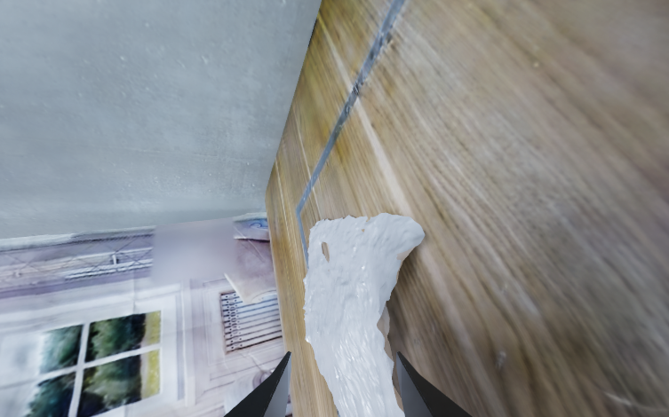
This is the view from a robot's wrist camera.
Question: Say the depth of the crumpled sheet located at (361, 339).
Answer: 0.289 m

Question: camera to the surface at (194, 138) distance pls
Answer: 0.587 m

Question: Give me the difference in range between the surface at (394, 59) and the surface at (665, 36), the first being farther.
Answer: 0.151 m

